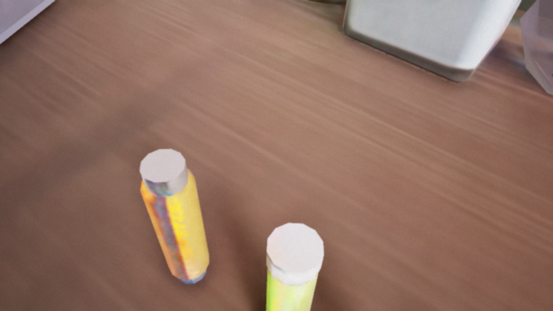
Measured in 3D, the distance from the orange-yellow spool at pixel column 174, row 188 to the yellow-green spool at pixel column 300, row 247 is thirty-eight millimetres.
Measured in 3D, the distance from the spot at column 241, row 116 to the spot at column 474, row 218 is one hundred twenty-six millimetres.
Measured in 3D, the distance from the spot at column 518, row 88 to the spot at column 481, row 8 is sixty-six millimetres.
Measured in 3D, the distance from the spot at column 318, row 186 to the spot at column 118, row 287 is ninety-four millimetres.
In this image, the depth of the orange-yellow spool at pixel column 174, row 188 is roughly one hundred two millimetres.
Between the yellow-green spool at pixel column 300, row 247 and the spot at column 474, row 218, the one closer to the camera is the yellow-green spool at pixel column 300, row 247.
